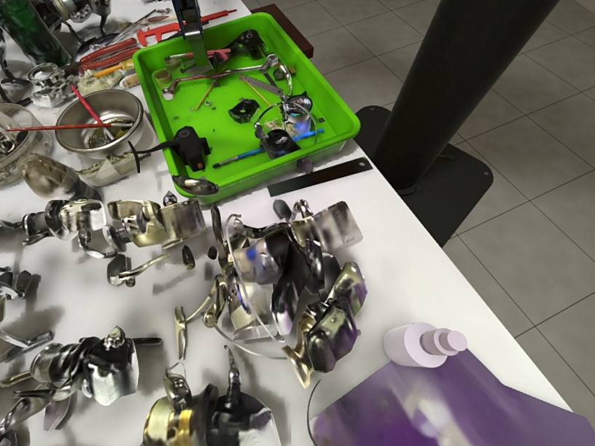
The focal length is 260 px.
- What's the depth to the ruler @ (301, 180)?
- Seen from the camera, the ruler @ (301, 180) lies at a depth of 40.5 cm.
- Who's farther from the camera here, the surface at (426, 281) or the shiny metallic fitting @ (337, 336)?
- Ranking the surface at (426, 281) and the shiny metallic fitting @ (337, 336) by depth, the farther comes out as the surface at (426, 281).
- Is the surface at (102, 113) less than 20 cm out from the lens?
- No.
